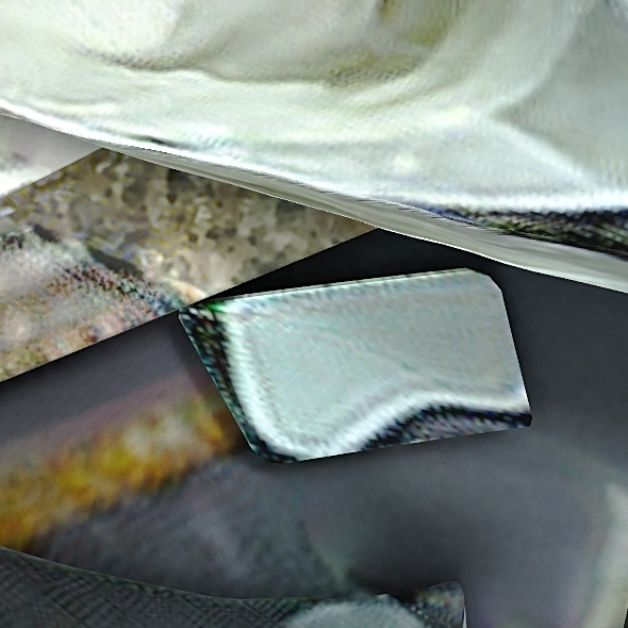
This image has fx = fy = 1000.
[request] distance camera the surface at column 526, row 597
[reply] 228 mm.
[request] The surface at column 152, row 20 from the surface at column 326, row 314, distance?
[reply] 66 mm.
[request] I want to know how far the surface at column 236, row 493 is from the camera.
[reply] 221 mm.
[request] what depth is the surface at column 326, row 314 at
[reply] 206 mm.
